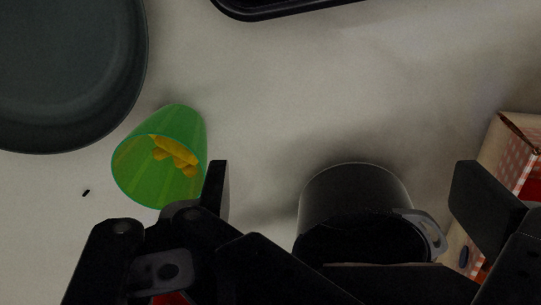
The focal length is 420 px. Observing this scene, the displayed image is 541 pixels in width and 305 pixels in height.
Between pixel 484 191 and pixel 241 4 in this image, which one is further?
pixel 241 4

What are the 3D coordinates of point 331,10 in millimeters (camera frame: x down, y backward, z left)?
(-113, -342, -49)

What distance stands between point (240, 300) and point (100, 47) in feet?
1.05

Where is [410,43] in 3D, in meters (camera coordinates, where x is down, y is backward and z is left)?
(-0.089, -0.354, -0.115)

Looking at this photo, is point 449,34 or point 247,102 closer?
point 449,34

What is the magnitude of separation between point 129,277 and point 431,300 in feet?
0.25

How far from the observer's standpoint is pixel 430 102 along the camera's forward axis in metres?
0.38

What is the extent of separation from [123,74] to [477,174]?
0.31 metres

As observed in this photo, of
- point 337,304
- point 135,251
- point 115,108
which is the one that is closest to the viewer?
point 337,304

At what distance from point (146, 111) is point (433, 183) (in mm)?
290

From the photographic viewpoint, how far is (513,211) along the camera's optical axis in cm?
12.8

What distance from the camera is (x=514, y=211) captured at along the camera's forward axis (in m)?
0.13

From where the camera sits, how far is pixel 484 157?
385 mm

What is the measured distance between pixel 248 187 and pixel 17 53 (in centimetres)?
24.8

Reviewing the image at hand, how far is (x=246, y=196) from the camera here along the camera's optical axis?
1.473 feet

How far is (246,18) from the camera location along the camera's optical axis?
318 millimetres

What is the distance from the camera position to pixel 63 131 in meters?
0.40

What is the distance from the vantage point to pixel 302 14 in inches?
13.56

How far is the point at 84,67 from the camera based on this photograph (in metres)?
0.37

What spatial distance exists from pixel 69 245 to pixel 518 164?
0.48m

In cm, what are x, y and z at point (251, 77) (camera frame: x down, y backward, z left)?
(-6.6, -37.6, 1.7)

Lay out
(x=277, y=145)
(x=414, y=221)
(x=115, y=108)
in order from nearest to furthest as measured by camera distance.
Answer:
(x=414, y=221), (x=115, y=108), (x=277, y=145)

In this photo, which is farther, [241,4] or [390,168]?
[390,168]
